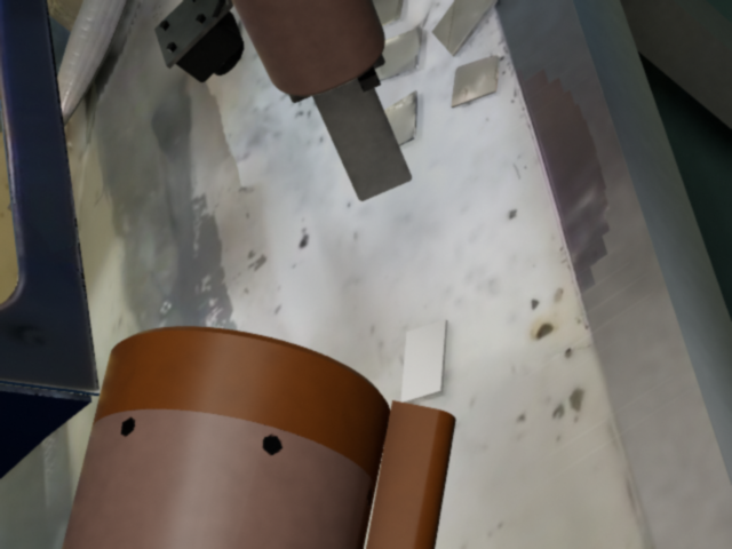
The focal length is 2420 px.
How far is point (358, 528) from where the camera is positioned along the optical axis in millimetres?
434

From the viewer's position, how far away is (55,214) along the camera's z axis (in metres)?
0.932

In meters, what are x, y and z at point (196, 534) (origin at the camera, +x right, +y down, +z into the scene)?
(-0.029, 0.045, 0.414)

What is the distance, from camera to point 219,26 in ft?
2.991

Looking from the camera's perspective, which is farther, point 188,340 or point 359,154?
point 359,154

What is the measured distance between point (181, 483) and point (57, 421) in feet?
1.550

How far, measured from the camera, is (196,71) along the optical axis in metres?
0.921

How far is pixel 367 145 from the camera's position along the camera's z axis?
941 millimetres

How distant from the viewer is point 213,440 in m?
0.421

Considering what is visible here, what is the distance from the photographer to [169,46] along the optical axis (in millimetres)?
916

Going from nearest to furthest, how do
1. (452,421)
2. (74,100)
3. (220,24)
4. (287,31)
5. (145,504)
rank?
(145,504), (452,421), (287,31), (220,24), (74,100)

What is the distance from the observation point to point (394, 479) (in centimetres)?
44.2

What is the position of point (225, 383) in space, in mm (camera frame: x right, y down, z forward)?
(-25, 19, 425)

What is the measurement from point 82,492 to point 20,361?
1.467ft

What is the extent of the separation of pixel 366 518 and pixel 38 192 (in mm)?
518

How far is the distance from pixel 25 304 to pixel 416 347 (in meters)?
0.184

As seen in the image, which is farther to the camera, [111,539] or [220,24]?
[220,24]

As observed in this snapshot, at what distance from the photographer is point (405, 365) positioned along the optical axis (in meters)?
1.002

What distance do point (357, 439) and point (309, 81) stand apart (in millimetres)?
441

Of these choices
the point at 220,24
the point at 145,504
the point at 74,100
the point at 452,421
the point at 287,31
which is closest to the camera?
the point at 145,504

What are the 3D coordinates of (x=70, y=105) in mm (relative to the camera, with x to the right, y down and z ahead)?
(-151, -86, 1236)

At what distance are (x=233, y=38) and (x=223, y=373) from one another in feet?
1.650
